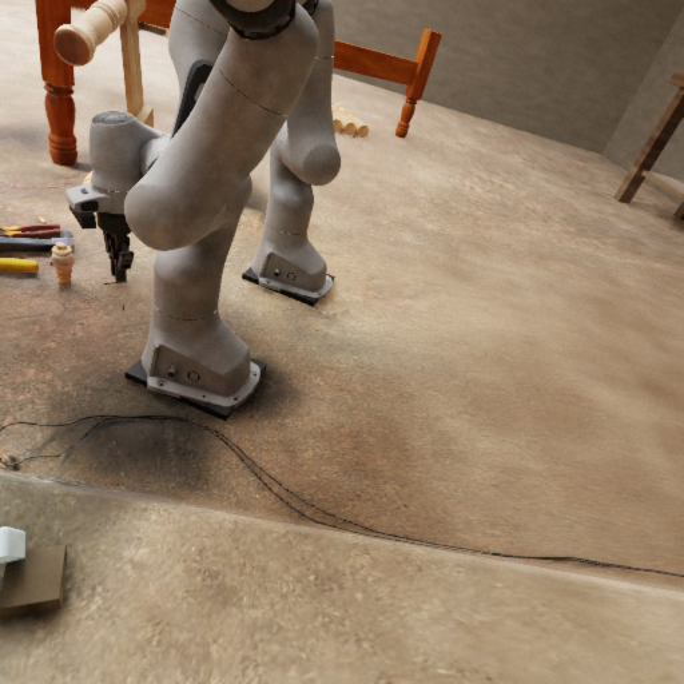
what's the real distance the surface at (7, 265) to the surface at (484, 446)
(in cm) Round it.
106 cm
From where this photo was taken, how far away is the surface at (7, 265), in cm? Round it.
102 cm
what depth is the small turned wooden post near (66, 257) at
(in cm) Round it.
101 cm
How far back from the lens is the surface at (380, 278), in cm? Round it.
146 cm
the depth at the surface at (261, 261), in cm? Round it.
124 cm
What's the camera's distance to the surface at (484, 446), in cm? Round it.
98 cm
